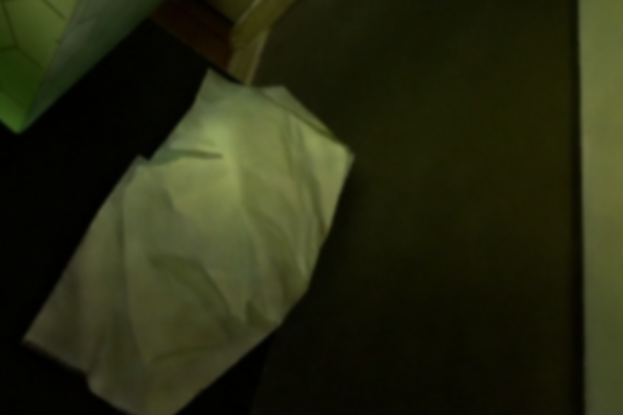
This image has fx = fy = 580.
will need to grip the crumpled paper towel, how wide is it 10.7 cm
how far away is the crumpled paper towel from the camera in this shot 29.8 cm
